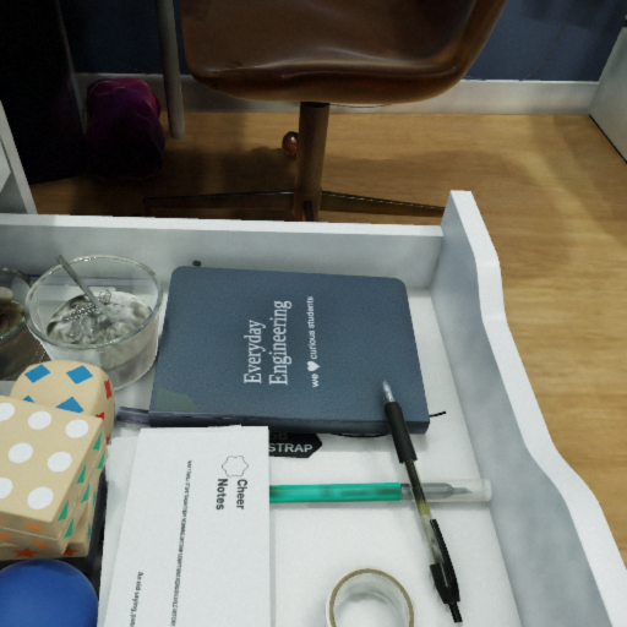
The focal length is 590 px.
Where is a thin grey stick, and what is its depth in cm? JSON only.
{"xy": [77, 281], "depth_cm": 39.5}
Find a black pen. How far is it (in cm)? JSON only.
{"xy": [443, 579], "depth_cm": 32.9}
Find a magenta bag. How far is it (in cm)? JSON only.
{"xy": [120, 105], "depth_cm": 131.7}
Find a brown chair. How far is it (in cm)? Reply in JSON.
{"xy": [379, 67], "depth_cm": 79.2}
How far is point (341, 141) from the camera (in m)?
1.598
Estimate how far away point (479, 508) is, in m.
0.372
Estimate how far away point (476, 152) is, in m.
1.613
